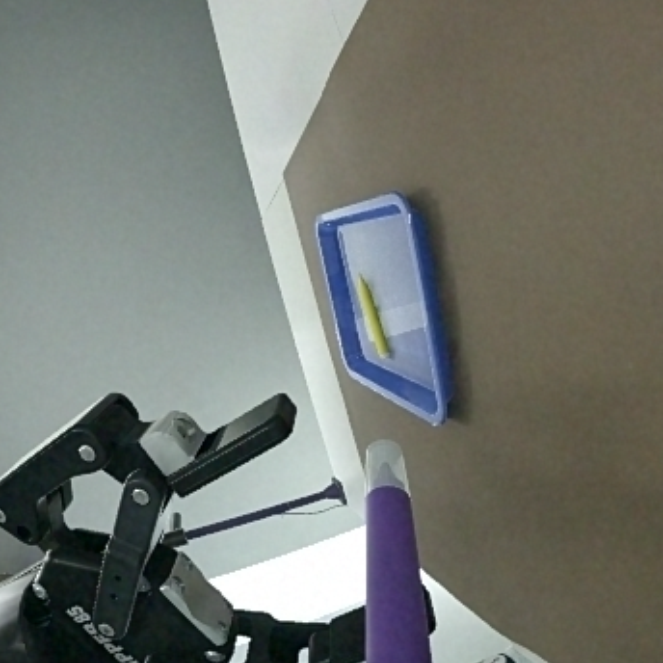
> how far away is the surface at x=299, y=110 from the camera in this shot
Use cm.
83.7
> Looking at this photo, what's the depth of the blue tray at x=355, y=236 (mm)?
723
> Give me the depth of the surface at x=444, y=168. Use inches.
18.3
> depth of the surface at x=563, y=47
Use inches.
11.0
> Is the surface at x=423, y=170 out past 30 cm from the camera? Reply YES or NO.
YES
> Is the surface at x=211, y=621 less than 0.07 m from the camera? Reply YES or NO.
NO
